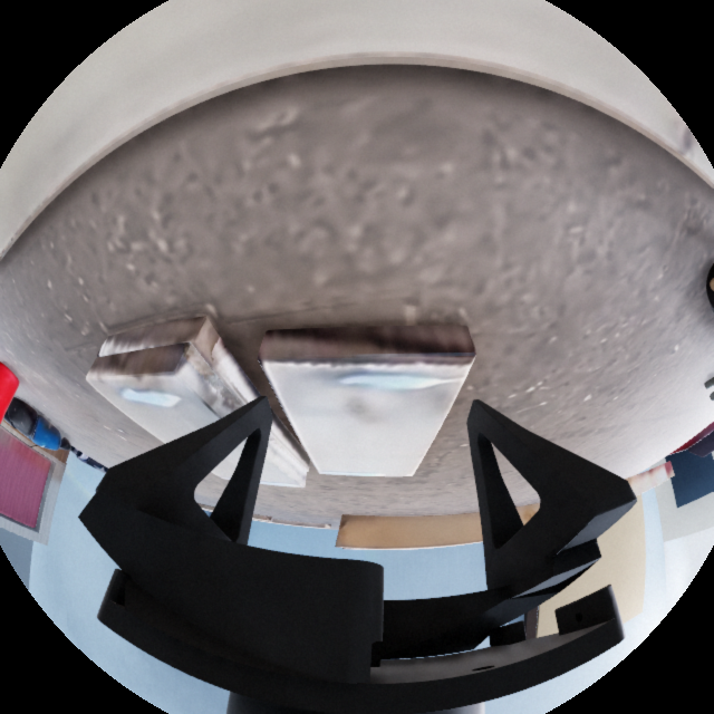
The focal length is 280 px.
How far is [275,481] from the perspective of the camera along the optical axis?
186mm

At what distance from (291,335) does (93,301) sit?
0.109m

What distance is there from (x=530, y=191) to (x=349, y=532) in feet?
2.012

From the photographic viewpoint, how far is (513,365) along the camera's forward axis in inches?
4.63

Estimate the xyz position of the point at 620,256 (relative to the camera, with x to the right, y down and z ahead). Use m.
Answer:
(0.098, -0.037, 0.065)

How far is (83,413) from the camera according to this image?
0.759 ft

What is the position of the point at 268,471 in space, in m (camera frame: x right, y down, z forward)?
(-0.057, 0.074, 0.163)

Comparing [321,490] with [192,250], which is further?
[321,490]

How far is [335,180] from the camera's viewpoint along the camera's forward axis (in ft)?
0.201

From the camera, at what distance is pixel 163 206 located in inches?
2.48

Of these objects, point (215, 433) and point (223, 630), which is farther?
point (215, 433)

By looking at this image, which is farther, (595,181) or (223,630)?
(595,181)

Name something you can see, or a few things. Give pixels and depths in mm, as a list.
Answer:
- flat rectangular block (179,334): 93 mm
- long wooden board (426,534): 507 mm

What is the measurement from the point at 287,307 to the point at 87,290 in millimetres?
106

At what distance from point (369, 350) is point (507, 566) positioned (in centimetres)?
8.9

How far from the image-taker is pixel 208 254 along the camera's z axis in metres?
0.079

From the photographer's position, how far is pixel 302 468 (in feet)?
0.644

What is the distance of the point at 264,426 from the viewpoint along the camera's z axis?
0.113 meters
